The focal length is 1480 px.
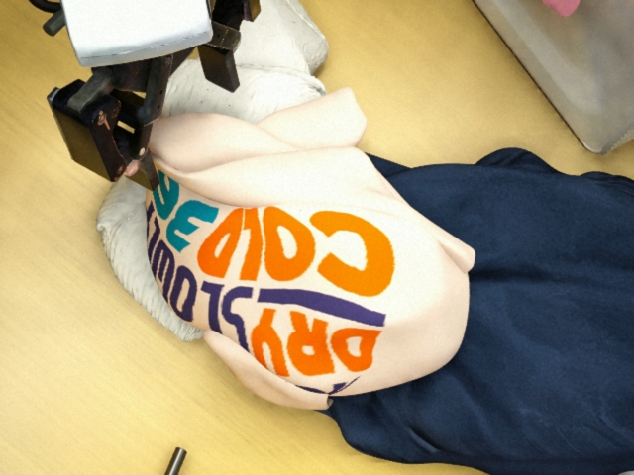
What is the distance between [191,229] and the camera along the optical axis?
34.75 inches

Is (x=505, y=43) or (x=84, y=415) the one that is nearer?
(x=84, y=415)

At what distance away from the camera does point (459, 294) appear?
0.873 meters

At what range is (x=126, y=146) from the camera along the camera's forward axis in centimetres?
80.4

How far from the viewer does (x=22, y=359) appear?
0.919 m

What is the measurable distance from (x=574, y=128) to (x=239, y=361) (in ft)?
1.022

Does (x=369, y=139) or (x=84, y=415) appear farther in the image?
(x=369, y=139)

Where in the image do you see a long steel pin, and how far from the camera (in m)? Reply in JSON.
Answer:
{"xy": [174, 463], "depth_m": 0.909}

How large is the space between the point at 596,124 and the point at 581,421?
0.724 ft

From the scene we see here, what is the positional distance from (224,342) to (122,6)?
288 mm

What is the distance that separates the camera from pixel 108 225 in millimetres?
937

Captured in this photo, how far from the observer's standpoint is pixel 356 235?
2.766ft

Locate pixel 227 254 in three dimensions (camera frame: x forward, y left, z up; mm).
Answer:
(867, 52, -10)

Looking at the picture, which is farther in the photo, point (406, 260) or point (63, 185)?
point (63, 185)

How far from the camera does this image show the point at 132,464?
2.992 ft

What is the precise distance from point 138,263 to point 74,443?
4.68 inches

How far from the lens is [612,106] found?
3.243 feet

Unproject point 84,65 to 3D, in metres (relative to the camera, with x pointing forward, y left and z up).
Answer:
(0.670, 0.105, 0.078)
